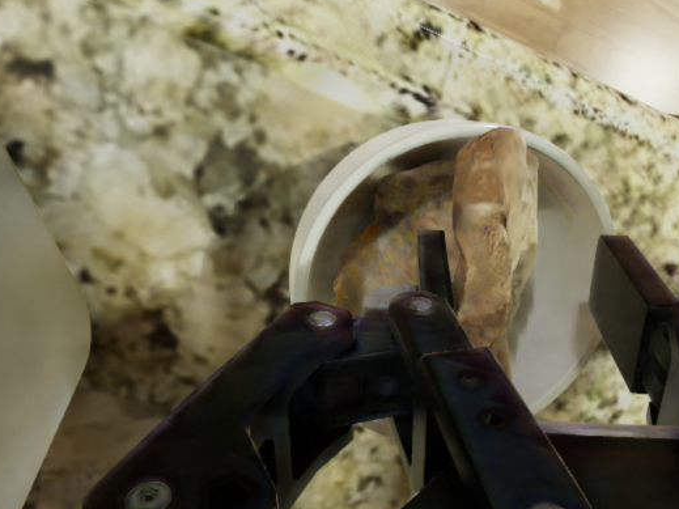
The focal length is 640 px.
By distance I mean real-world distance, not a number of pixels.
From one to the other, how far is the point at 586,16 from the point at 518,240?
116.8 centimetres

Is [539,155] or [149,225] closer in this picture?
[539,155]

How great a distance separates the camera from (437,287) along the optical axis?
0.133m

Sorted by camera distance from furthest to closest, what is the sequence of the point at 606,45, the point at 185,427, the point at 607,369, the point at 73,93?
the point at 606,45, the point at 607,369, the point at 73,93, the point at 185,427

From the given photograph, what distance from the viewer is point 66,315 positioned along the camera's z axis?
0.665ft

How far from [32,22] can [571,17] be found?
1137mm

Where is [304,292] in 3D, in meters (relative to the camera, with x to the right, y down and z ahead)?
(-0.010, 0.011, 0.191)

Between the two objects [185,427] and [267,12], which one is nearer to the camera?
[185,427]

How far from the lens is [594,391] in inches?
11.53

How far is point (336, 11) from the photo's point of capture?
0.225m

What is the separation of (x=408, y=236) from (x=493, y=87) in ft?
0.232

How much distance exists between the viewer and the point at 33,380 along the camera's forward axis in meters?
0.167

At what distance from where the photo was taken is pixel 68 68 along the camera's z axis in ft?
0.710

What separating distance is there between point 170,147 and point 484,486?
0.184 meters

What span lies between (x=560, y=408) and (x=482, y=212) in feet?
0.584

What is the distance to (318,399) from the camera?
122mm

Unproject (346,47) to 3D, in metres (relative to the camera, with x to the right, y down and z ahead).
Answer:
(0.002, -0.074, 0.229)

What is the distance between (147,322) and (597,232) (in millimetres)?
165

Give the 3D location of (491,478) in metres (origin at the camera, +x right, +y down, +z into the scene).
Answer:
(0.018, 0.027, 0.077)

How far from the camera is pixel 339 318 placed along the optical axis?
4.68 inches

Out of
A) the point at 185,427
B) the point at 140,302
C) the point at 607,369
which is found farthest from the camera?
the point at 607,369

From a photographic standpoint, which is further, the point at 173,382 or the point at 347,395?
the point at 173,382

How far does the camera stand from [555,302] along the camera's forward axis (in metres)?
0.235
